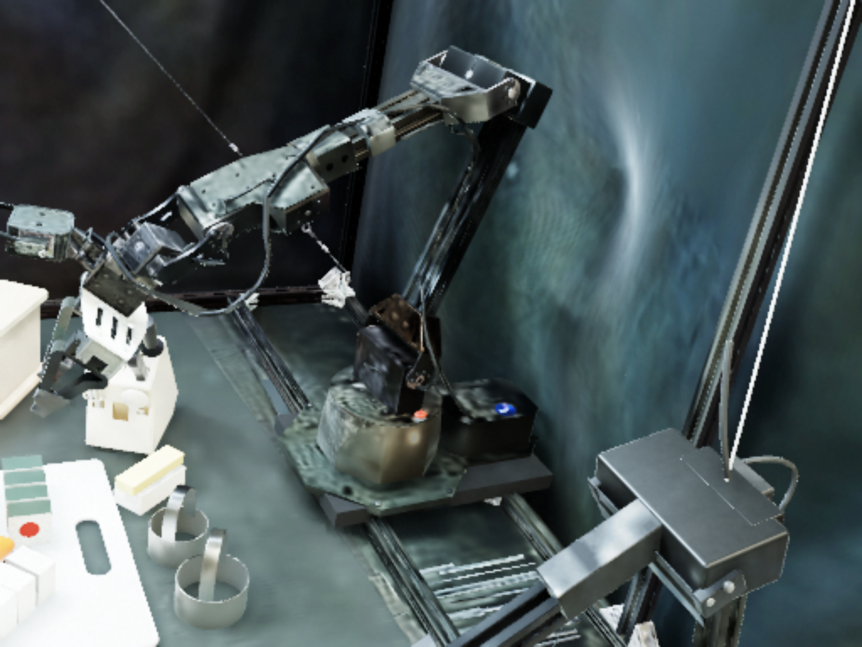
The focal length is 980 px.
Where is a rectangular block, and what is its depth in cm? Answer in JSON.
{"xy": [157, 496], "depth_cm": 100.7}
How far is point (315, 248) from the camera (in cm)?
147.2
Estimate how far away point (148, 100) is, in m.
1.25
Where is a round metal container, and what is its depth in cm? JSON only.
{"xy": [165, 518], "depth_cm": 91.3}
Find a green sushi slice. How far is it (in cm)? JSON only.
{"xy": [27, 492], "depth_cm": 92.7}
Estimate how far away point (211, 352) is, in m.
1.30
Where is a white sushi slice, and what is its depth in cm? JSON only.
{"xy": [9, 573], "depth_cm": 83.3}
